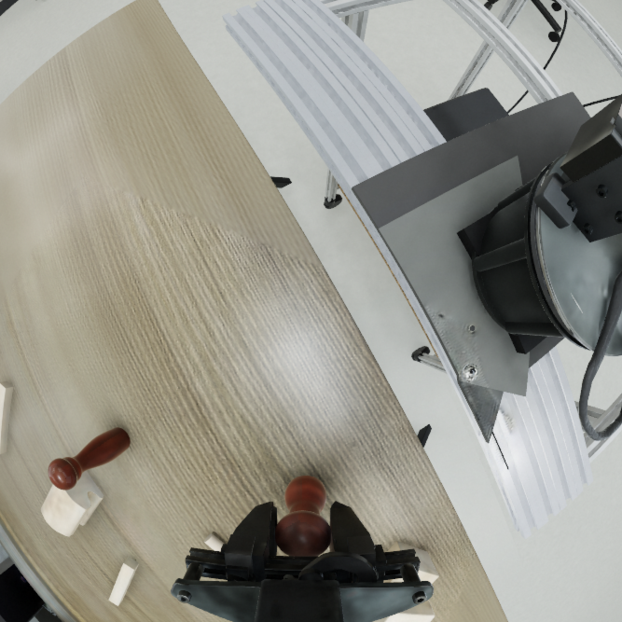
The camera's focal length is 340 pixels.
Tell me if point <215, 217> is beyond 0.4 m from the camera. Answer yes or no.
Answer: No.
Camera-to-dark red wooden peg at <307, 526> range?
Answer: 0.134 m.
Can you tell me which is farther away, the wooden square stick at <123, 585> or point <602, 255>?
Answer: The wooden square stick at <123, 585>.
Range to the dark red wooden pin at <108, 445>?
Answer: 0.170 m.
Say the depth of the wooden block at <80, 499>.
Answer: 0.172 m.
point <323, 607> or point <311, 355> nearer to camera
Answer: Point <323, 607>.
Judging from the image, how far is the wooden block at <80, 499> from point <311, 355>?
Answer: 0.194 m.
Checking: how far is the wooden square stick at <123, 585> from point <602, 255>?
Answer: 0.383 m.
